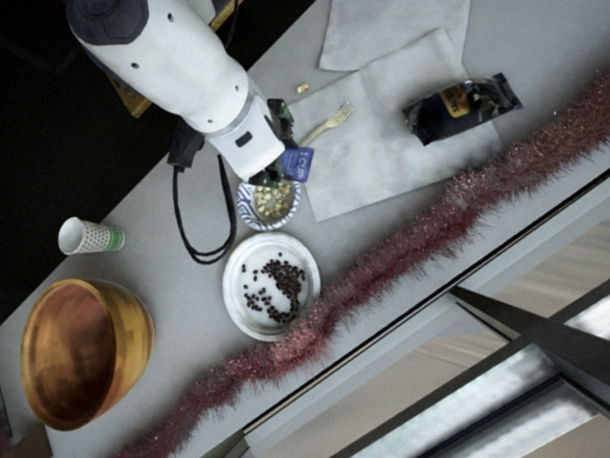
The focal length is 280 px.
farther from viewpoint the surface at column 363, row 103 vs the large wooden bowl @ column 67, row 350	The large wooden bowl @ column 67, row 350.
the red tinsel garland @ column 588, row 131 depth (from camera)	41.1 centimeters.
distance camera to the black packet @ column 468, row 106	44.7 centimeters.
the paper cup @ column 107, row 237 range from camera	70.5 centimeters.
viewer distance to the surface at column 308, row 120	61.4 centimeters.
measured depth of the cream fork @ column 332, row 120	59.3 centimeters.
